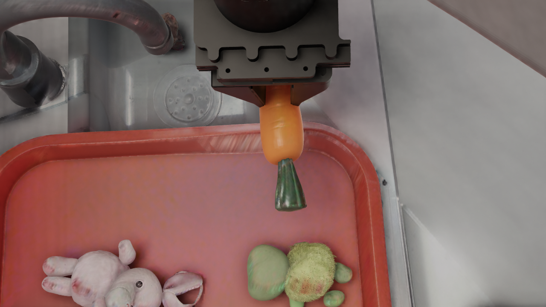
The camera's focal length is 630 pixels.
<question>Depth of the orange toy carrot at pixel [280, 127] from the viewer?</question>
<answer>approximately 15 inches</answer>
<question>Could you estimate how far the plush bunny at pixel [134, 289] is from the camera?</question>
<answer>approximately 17 inches</answer>
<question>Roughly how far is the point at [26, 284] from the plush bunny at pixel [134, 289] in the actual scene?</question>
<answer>approximately 4 inches</answer>
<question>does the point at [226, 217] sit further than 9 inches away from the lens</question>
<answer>yep</answer>
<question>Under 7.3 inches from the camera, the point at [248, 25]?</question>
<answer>nope</answer>
